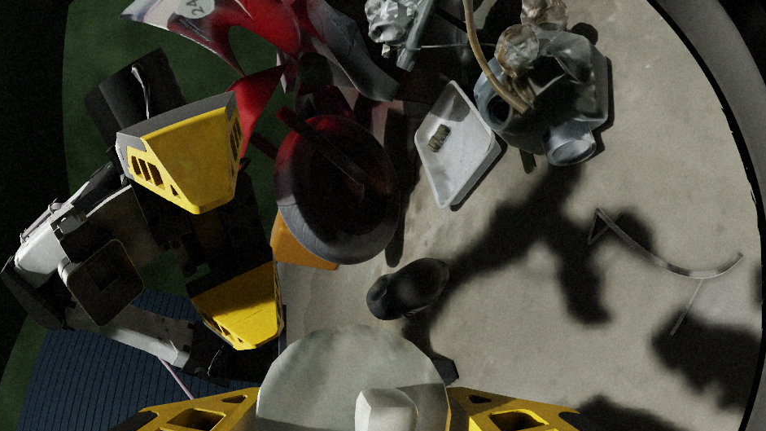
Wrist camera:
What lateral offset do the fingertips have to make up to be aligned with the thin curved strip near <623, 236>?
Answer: 14 inches to the right.
